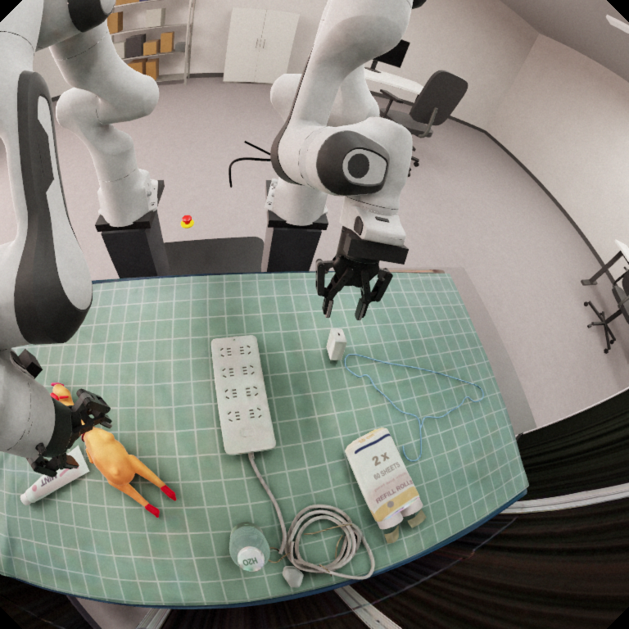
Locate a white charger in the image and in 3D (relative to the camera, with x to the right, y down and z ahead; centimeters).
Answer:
(338, 350), at (4.8, 7.1, 58.4)

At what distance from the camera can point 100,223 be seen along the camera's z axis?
2.096 feet

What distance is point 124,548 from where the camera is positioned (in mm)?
324

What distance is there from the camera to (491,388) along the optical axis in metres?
0.672

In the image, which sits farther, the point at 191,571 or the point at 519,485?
the point at 519,485

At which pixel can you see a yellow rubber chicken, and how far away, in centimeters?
(122, 463), 36.8 centimeters

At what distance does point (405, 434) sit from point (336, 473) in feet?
0.557

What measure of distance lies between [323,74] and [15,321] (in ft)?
1.560

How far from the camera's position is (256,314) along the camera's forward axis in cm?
63.5

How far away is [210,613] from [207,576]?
1.327 ft

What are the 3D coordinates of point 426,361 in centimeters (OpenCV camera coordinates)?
(26.9, 11.3, 67.0)

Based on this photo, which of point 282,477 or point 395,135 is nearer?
point 395,135

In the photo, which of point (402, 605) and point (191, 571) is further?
point (402, 605)

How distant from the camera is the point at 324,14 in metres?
0.360

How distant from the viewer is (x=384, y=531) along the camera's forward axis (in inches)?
17.58

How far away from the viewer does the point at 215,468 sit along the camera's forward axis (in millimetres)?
453

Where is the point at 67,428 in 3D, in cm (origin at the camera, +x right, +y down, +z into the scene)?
(-28.2, 13.1, 23.7)

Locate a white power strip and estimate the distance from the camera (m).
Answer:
(239, 426), 0.477 m

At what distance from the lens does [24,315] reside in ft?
0.479

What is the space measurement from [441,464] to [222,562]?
1.557ft
